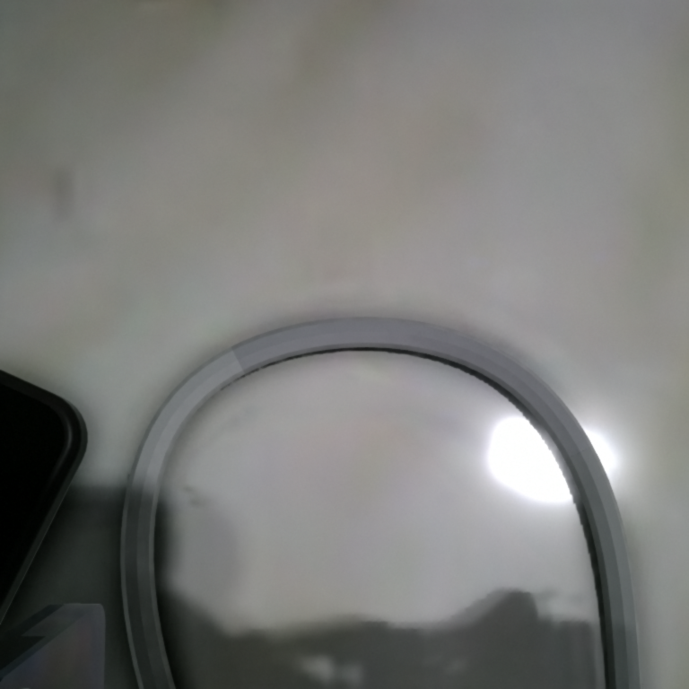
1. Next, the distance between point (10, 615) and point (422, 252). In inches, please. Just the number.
4.6
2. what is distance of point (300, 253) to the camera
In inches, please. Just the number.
7.3
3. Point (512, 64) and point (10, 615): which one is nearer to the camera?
point (10, 615)
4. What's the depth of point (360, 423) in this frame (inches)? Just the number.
7.0
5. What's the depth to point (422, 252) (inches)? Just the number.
7.3
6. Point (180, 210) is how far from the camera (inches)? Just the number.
7.3
